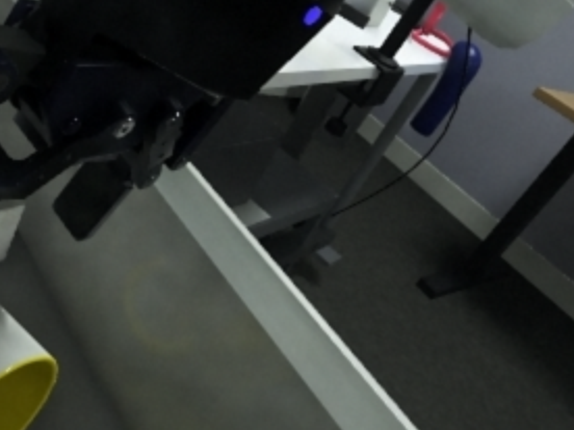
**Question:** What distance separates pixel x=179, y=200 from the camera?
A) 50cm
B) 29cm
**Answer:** B

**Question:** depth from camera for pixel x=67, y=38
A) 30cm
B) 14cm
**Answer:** B

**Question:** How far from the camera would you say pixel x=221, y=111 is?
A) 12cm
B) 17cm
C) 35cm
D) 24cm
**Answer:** D

